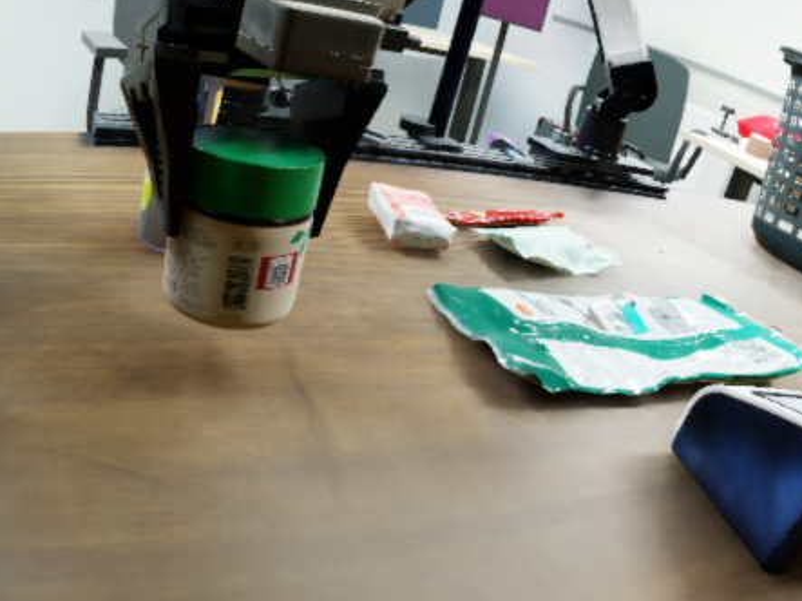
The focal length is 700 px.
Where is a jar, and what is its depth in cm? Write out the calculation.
Position in the image: (218, 288)
Opposite edges: (164, 260), (300, 274)
Span in pixels = sqrt((300 - 164)^2 + (274 - 260)^2) = 137 px
Physical span: about 6.4 cm
Distance = focal length * physical span / span in pixels = 700 * 6.4 / 137 = 32.7 cm
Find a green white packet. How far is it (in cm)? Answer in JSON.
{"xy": [562, 355], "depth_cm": 41.1}
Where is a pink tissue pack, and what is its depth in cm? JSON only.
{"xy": [401, 223], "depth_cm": 52.3}
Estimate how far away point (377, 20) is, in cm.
22.6
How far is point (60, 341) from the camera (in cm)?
34.1
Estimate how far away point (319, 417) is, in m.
0.336
